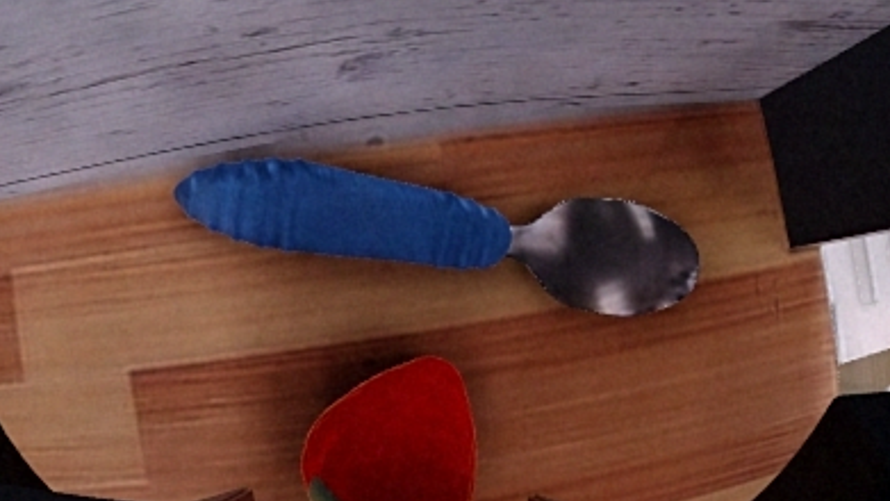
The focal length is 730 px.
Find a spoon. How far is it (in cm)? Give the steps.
Location: (617, 253)
Endpoints: (175, 184), (698, 271)
Apparent size = √((698 - 175)² + (271 - 184)²) = 530 px
Physical size ≈ 13.8 cm
Distance from the camera = focal length · physical size / apparent size = 730 · 13.8 / 530 = 19.0 cm
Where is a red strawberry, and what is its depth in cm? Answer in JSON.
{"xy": [363, 447], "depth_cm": 14.8}
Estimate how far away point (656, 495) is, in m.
0.185
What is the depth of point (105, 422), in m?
0.179
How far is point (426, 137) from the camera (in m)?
0.193
